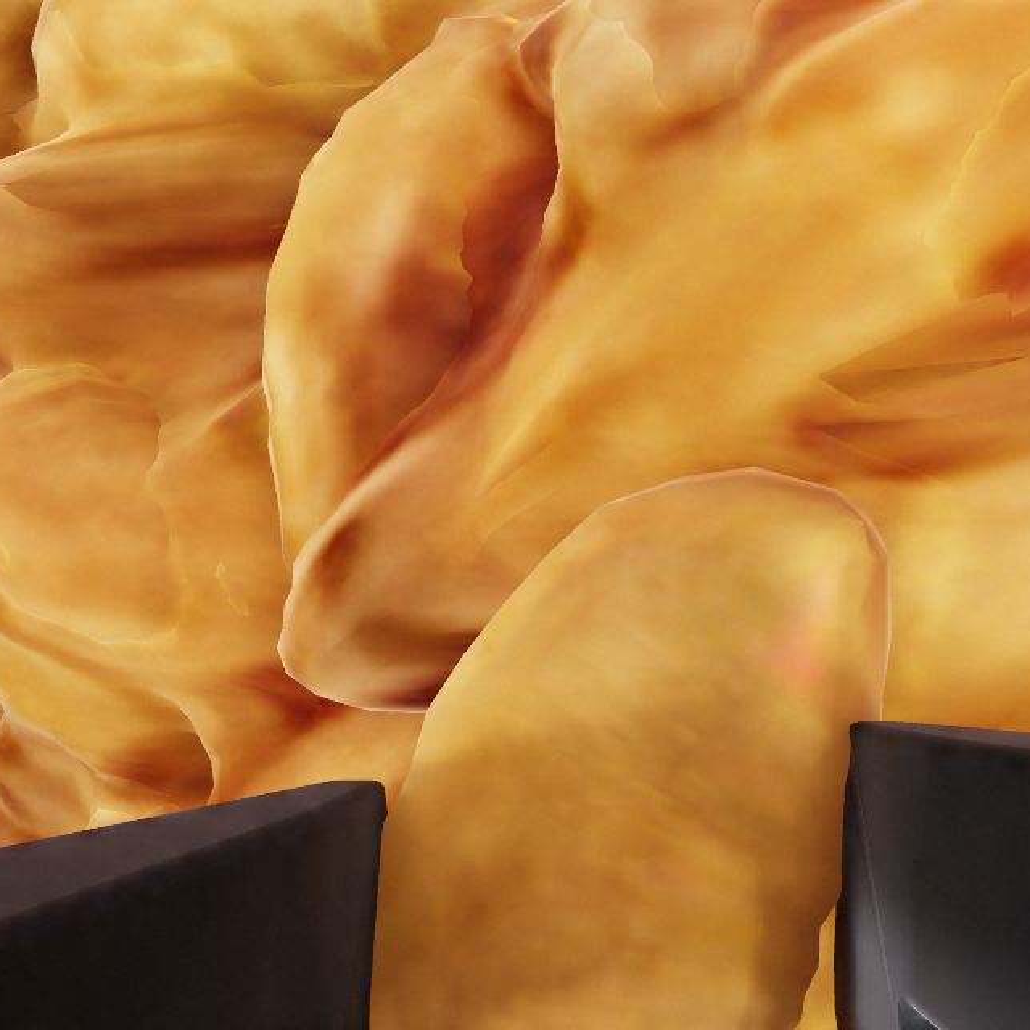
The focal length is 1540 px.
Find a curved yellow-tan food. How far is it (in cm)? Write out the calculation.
Position in the image: (713, 773)
Edge pixels: (418, 737), (847, 768)
Apparent span = sqrt((847 - 418)^2 + (768 - 737)^2) = 430 px
Physical span: about 1.9 cm
Depth = focal length * physical span / apparent span = 1540 * 1.9 / 430 = 6.8 cm
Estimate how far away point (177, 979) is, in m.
0.04
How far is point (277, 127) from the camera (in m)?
0.14
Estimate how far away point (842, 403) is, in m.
0.09
